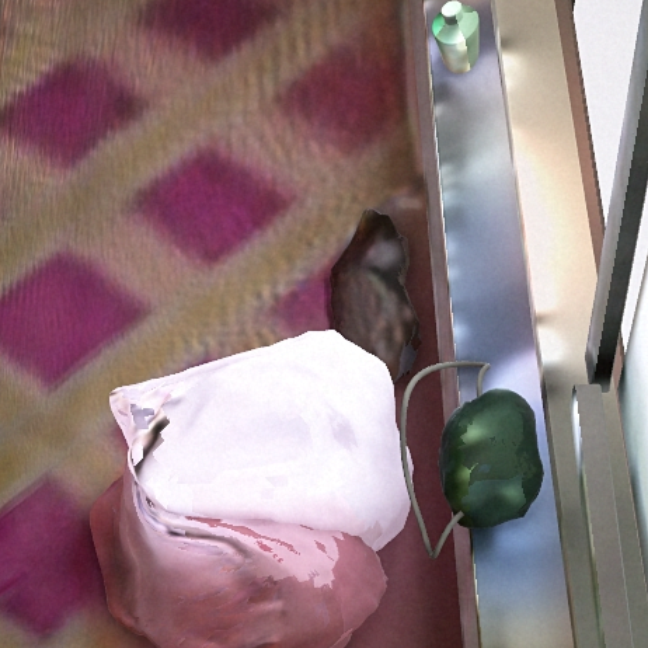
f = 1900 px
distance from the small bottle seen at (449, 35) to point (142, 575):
0.67 m
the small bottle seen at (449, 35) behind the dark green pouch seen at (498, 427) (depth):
0.31 m
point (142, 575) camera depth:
1.96 m
